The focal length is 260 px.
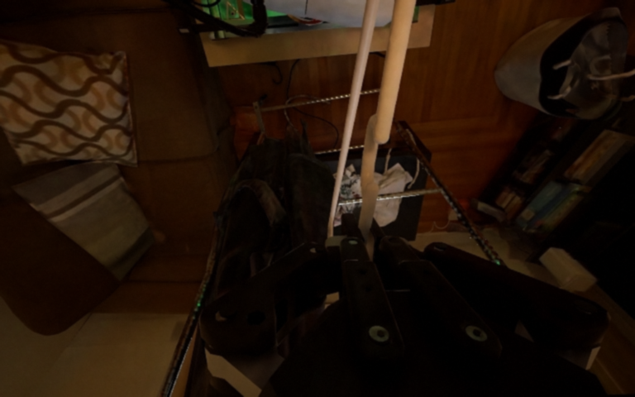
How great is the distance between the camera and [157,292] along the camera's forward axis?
4.799ft

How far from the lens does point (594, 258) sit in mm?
1342

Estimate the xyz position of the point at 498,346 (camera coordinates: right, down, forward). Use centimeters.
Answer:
(4.4, 3.6, 6.4)

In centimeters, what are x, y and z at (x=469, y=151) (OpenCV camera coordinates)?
(98.2, -30.2, 170.2)

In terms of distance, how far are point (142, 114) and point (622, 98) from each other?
1997 millimetres

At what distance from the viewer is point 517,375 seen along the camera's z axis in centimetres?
6.4

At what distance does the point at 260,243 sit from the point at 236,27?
0.459m

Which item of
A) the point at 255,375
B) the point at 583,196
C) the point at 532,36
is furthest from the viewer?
the point at 583,196

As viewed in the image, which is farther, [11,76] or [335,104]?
[335,104]

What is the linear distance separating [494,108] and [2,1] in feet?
7.229

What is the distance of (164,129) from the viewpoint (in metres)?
1.118

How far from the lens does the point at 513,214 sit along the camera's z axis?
1.668m

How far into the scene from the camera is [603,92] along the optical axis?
3.878 ft

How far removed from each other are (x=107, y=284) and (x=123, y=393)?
1.829ft

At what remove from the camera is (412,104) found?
5.001 feet

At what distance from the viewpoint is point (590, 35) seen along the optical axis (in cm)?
112.3

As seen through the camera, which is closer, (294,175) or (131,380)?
(294,175)

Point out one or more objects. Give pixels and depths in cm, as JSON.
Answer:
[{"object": "clothes rack", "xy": [489, 253], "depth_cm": 60.2}, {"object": "white coat hanger", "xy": [377, 124], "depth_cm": 10.8}, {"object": "striped pillow", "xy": [102, 198], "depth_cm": 117.2}, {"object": "patterned pillow", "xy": [44, 98], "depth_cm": 83.1}, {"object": "basket", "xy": [552, 57], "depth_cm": 107.1}]
